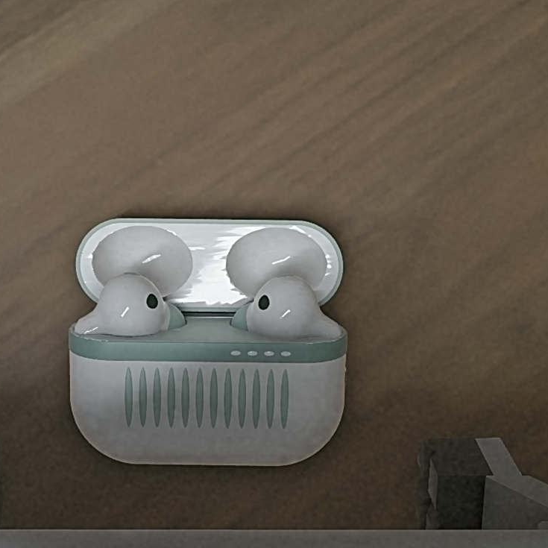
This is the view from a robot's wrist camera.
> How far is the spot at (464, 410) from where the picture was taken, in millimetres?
254 millimetres.
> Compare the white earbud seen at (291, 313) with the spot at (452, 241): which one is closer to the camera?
The white earbud seen at (291, 313).
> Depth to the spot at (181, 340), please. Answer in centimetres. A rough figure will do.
23 centimetres.
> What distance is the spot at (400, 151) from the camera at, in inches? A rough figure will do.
11 inches.
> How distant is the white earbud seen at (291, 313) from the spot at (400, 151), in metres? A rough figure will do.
0.06 metres.
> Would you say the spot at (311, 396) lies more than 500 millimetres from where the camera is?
Nope.
